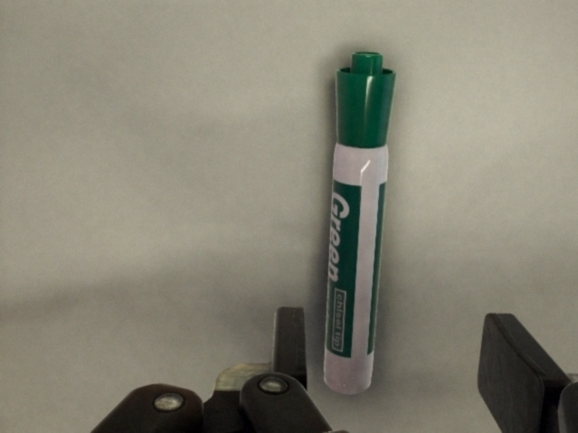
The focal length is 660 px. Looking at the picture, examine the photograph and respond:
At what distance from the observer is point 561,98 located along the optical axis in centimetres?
22.2

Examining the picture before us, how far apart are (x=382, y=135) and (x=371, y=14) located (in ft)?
0.128

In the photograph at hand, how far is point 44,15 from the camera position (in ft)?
0.691

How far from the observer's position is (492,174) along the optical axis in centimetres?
23.1

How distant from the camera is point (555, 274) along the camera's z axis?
0.245 metres

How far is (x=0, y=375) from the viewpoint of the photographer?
0.255m

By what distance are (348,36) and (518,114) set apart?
6.4 centimetres

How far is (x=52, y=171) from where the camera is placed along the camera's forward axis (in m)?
0.228

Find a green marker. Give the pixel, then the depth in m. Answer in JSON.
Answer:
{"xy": [361, 277], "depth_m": 0.224}

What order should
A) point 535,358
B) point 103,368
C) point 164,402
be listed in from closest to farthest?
point 164,402, point 535,358, point 103,368

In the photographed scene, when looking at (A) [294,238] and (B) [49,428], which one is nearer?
(A) [294,238]

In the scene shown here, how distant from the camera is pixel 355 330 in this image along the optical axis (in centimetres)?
23.0

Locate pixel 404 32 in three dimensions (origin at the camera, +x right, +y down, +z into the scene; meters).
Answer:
(0.037, -0.060, 0.214)

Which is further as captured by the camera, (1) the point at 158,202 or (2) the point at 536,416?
(1) the point at 158,202

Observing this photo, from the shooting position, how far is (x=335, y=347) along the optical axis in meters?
0.235

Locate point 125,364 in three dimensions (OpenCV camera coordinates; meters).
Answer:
(-0.063, 0.057, 0.255)

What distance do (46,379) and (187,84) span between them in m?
0.128

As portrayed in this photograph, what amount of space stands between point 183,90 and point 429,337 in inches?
5.10
